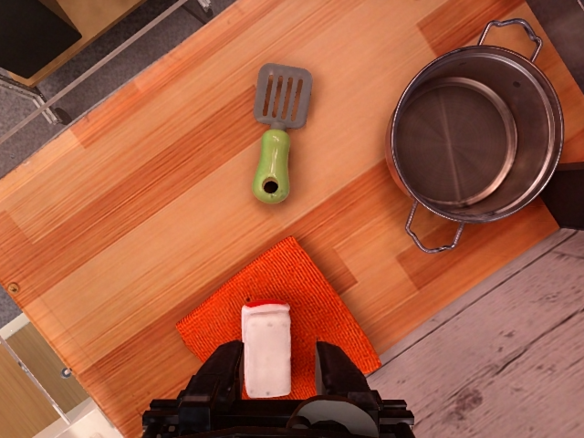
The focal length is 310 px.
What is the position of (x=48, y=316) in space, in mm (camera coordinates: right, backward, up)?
(-169, -213, -68)

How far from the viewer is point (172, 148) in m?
0.207

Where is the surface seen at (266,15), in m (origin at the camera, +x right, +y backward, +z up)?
(-0.017, -0.202, 0.132)

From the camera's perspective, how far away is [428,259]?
21.9 centimetres

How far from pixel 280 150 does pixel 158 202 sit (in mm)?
90

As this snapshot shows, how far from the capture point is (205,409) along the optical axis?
0.353ft

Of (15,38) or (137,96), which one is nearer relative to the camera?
(137,96)

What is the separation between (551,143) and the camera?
188 mm

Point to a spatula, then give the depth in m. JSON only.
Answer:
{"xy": [277, 147], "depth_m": 0.193}

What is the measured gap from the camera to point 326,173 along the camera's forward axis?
0.212m

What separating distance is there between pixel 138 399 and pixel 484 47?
314 mm

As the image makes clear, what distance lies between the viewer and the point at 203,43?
0.203 meters

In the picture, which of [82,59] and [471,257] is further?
[82,59]

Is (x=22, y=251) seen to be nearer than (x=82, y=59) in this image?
Yes

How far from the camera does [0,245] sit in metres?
0.208

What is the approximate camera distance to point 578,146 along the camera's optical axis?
216 millimetres

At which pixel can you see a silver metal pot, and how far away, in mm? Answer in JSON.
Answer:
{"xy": [466, 130], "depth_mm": 210}

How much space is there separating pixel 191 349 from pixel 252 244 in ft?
0.272

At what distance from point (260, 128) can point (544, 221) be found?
0.203 m
